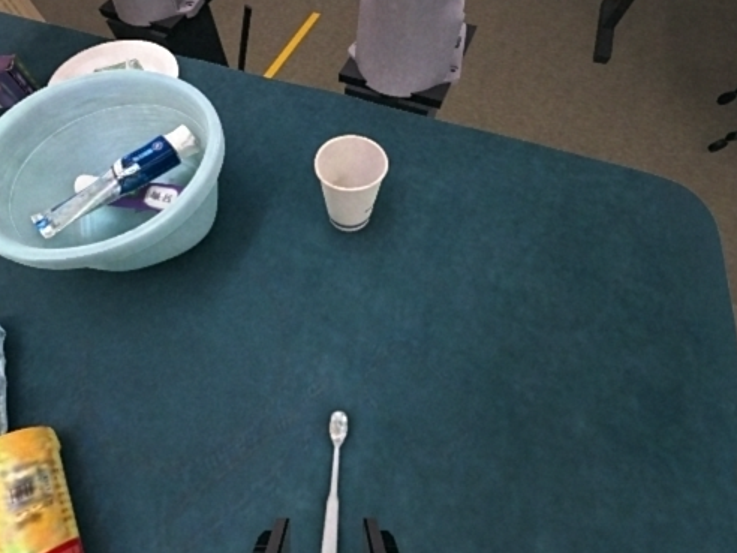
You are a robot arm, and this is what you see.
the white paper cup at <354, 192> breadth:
0.07 m
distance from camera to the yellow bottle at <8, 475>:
0.23 m
